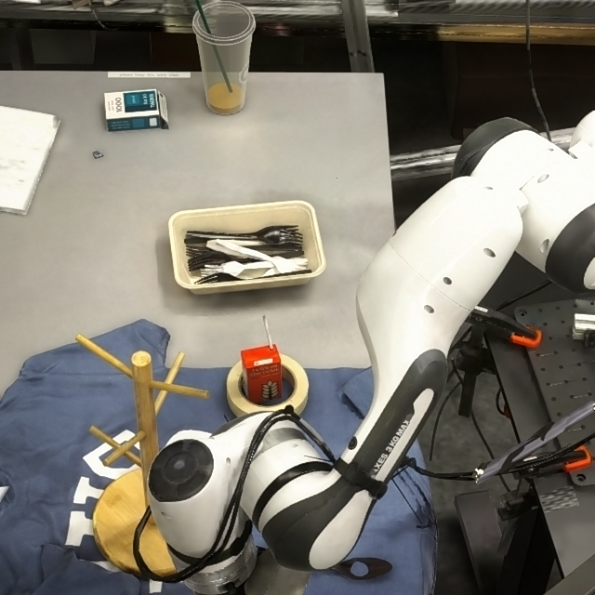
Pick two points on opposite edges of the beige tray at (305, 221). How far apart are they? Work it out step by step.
True size ≈ 22.1 cm
Opposite edges: (172, 254), (321, 240)
Size in the image = √((321 - 172)² + (254 - 240)²) = 150 px
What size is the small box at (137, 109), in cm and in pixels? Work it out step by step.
True size ≈ 9.8 cm
Opposite edges: (106, 112), (166, 107)
Size in the image = √((166 - 106)² + (112 - 107)²) = 60 px
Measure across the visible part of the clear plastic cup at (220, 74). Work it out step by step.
True size ≈ 7.2 cm
Opposite edges: (202, 75), (248, 74)
Size in the image = √((248 - 202)² + (75 - 74)²) = 46 px
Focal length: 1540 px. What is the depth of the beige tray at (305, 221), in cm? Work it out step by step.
Distance from the camera = focal length × true size / size in the image = 1540 × 22.1 / 150 = 226.9 cm
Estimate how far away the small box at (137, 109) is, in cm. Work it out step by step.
Distance from the camera = focal length × true size / size in the image = 1540 × 9.8 / 60 = 251.5 cm
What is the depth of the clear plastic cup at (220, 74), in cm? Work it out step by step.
Distance from the camera = focal length × true size / size in the image = 1540 × 7.2 / 46 = 241.0 cm
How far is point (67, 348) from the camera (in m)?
2.18
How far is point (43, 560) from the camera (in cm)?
196.0
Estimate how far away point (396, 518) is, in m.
2.02
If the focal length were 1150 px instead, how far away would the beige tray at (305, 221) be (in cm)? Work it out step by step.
Distance from the camera = focal length × true size / size in the image = 1150 × 22.1 / 150 = 169.4 cm
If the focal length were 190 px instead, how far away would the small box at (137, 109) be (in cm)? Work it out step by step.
Distance from the camera = focal length × true size / size in the image = 190 × 9.8 / 60 = 31.0 cm
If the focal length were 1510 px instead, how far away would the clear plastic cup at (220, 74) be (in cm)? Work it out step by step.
Distance from the camera = focal length × true size / size in the image = 1510 × 7.2 / 46 = 236.3 cm
